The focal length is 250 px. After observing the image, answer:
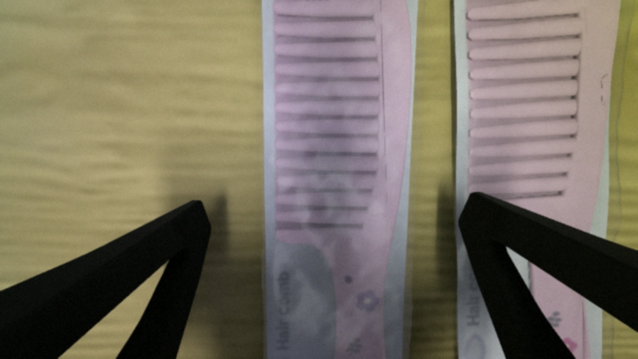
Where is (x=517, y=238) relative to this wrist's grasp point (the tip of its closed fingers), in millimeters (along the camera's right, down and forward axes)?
(43, 4, -23)

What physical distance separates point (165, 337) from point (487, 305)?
0.290 feet

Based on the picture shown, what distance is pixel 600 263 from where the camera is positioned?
4.4 cm

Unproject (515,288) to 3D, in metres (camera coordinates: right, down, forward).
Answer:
(0.052, 0.029, 0.067)

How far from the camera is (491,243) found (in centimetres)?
7.2

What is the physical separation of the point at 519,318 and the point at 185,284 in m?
0.089

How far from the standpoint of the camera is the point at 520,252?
61 mm

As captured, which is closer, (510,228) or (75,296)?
(75,296)

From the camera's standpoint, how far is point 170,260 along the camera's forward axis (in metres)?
0.073

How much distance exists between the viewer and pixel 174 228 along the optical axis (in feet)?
0.217

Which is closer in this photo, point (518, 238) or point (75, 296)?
point (75, 296)

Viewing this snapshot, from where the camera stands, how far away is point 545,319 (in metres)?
0.063

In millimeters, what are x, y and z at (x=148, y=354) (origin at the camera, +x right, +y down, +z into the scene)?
(-42, 43, 61)

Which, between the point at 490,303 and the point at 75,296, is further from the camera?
the point at 490,303

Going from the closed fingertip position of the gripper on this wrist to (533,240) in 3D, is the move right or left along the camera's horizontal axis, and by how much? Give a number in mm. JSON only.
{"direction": "right", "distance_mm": 44}

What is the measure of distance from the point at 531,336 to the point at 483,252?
0.070ft

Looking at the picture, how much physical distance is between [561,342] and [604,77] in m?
0.094

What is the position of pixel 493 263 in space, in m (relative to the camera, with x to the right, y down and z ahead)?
(0.049, 0.024, 0.071)

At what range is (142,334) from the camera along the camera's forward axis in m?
0.063

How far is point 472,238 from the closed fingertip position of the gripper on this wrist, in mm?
44

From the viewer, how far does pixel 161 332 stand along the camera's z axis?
6.4 centimetres

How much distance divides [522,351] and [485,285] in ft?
0.054

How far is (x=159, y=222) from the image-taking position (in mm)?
63
